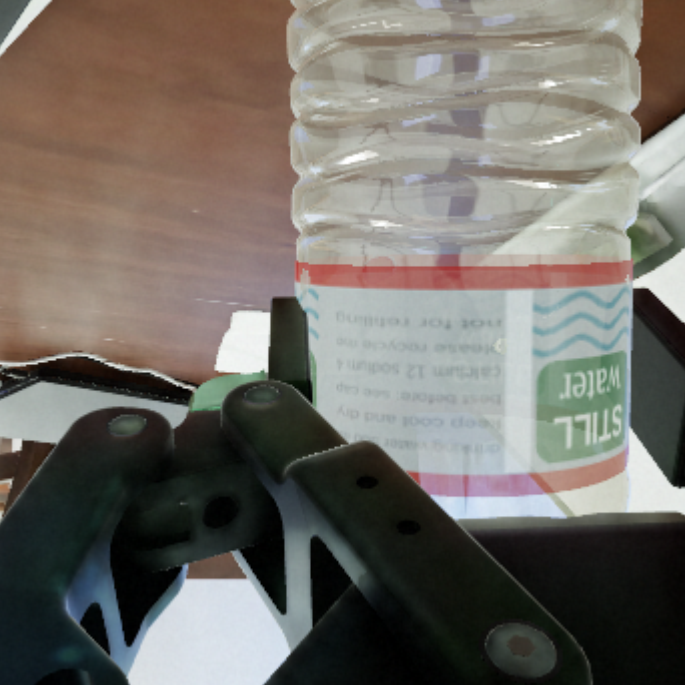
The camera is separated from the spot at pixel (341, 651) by 8.2 cm.
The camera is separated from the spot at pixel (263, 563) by 12.4 cm.
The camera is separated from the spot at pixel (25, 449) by 107.1 cm.
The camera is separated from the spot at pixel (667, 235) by 41.9 cm.
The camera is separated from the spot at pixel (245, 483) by 11.9 cm.
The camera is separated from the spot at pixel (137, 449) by 10.9 cm.
